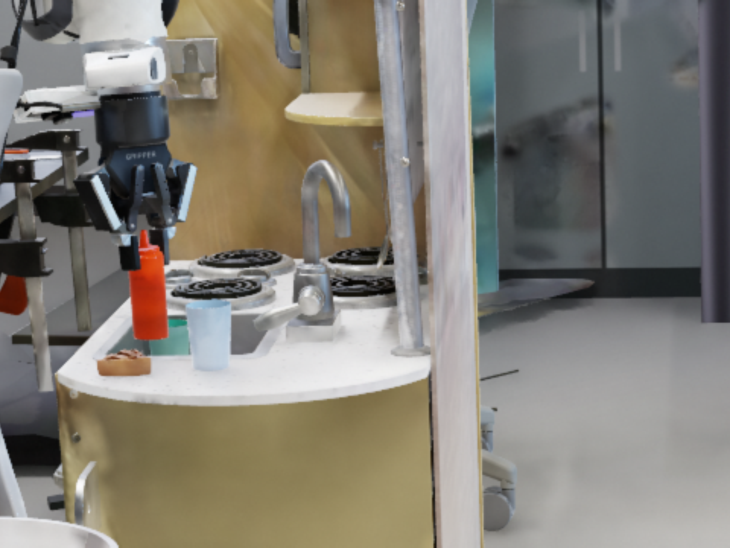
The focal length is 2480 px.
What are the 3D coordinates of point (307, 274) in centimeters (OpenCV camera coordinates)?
(-6.2, 0.1, 268.6)

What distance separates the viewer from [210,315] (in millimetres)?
2528

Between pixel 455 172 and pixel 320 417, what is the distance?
0.47 m

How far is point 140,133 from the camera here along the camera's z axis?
8.008 ft

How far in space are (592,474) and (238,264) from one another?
1.35 metres

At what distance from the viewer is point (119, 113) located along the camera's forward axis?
2.44m

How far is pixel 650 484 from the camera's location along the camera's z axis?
416.6 cm

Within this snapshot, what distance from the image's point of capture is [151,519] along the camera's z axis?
2628mm

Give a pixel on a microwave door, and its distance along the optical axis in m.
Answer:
(283, 57), 2.852 m

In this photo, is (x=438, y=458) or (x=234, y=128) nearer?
(x=438, y=458)

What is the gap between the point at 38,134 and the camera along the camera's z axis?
3.05 metres

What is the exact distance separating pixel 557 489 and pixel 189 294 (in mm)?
1423

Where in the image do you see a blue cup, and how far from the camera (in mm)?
(212,315), 2528 mm

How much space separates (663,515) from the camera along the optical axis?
3982mm

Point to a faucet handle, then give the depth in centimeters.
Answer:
[307, 300], 265.4 centimeters

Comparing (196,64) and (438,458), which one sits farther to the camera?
(196,64)

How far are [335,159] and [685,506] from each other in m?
1.16

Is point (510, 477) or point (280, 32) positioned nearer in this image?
point (280, 32)

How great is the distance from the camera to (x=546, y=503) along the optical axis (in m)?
4.08

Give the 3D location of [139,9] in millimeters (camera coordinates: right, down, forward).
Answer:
(-221, -258, 2431)
